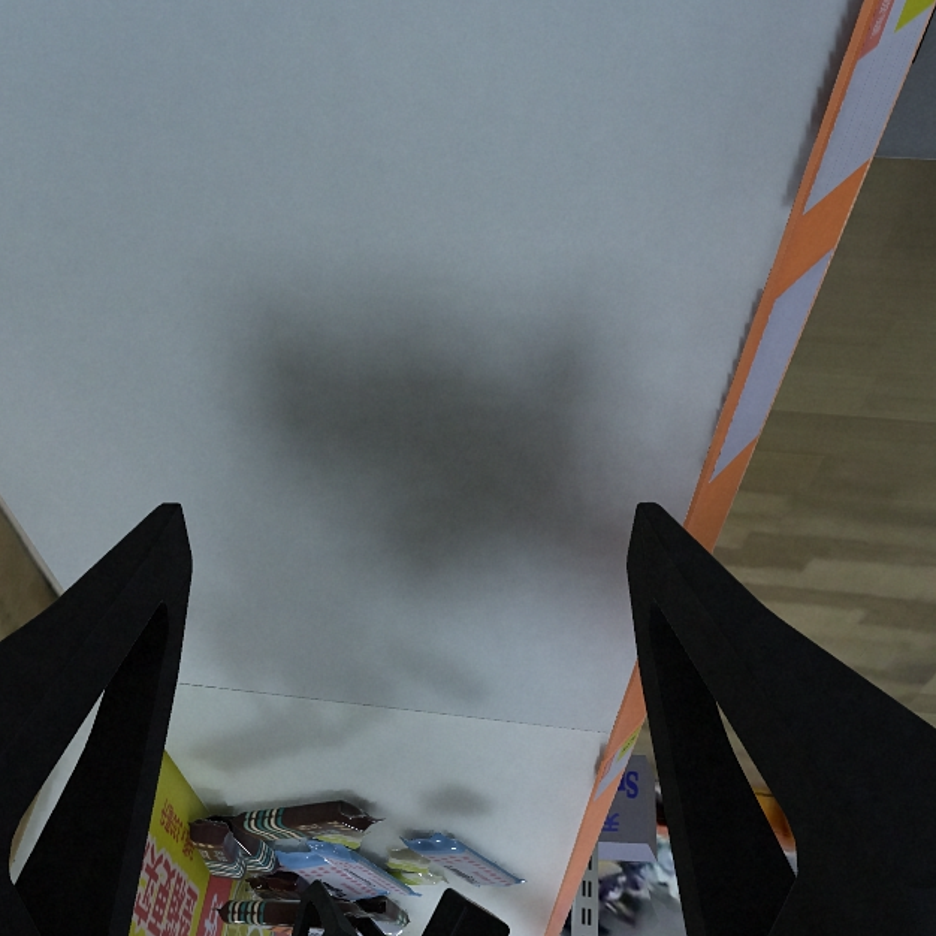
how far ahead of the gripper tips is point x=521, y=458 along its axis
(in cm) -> 16.1 centimetres
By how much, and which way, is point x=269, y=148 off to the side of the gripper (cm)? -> 3.9 centimetres to the left
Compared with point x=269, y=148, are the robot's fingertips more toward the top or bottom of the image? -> bottom
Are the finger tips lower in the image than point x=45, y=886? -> no
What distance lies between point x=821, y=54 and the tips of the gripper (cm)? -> 15.3 centimetres
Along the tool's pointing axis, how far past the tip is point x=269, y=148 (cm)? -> 14.0 centimetres
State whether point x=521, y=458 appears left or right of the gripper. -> right
